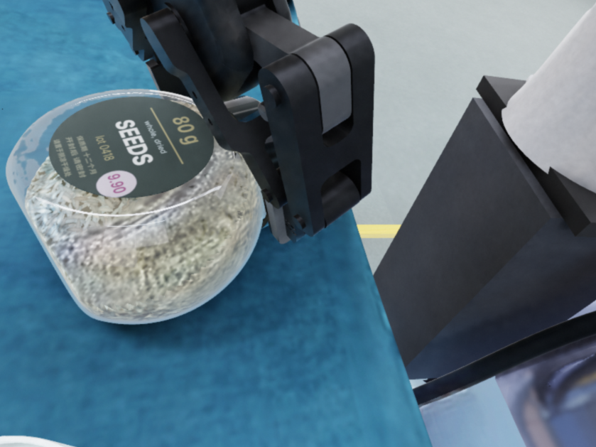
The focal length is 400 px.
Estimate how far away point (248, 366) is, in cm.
16.2
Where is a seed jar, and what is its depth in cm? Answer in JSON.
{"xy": [91, 171], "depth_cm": 13.0}
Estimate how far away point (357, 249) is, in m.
0.21
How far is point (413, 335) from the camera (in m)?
0.45
